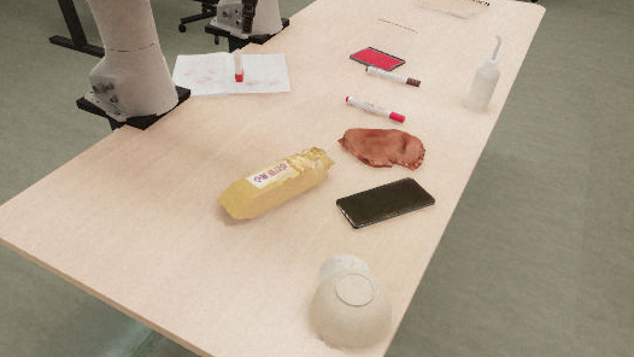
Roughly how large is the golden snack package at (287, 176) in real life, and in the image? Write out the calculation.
Real size: about 21.5 cm
Edges: (225, 208), (329, 156)
Apparent size = sqrt((329 - 225)^2 + (208 - 156)^2) = 116 px
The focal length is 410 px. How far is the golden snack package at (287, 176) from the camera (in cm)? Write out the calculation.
Depth = focal length * real size / apparent size = 410 * 21.5 / 116 = 76.0 cm
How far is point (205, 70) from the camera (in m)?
1.070
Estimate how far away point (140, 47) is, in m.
0.821
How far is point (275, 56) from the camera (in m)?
1.134
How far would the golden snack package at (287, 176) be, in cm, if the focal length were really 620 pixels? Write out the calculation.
Depth = focal length * real size / apparent size = 620 * 21.5 / 116 = 114.9 cm
